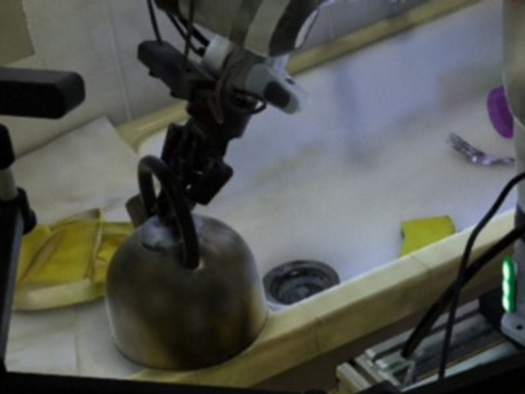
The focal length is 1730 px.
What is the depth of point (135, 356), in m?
2.044
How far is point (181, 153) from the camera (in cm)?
200.0
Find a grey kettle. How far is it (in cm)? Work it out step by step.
Position in the image: (151, 325)
Edge pixels: (155, 156), (200, 370)
Size in the image = sqrt((200 - 155)^2 + (370 - 156)^2) = 219 px
True size ≈ 25.7 cm
Depth = focal length * true size / size in the image = 1730 * 25.7 / 219 = 203.0 cm
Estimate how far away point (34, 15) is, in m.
2.346
